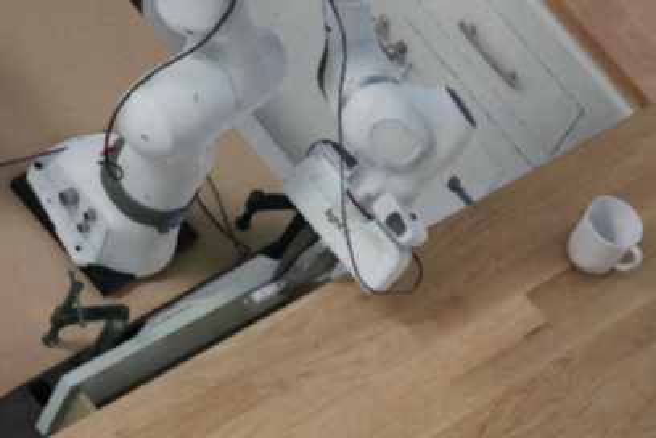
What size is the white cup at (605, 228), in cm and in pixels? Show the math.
Actual size ≈ 10.5 cm
Edges: (605, 196), (605, 272)
Apparent size = 272 - 196 = 76 px
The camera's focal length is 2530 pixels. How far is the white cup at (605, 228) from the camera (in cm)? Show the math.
Distance = focal length × actual size / apparent size = 2530 × 10.5 / 76 = 349.5 cm
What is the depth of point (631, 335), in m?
3.477
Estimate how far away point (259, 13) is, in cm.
427.3
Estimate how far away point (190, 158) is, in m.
3.136
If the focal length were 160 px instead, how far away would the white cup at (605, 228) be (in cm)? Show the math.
Distance = focal length × actual size / apparent size = 160 × 10.5 / 76 = 22.1 cm
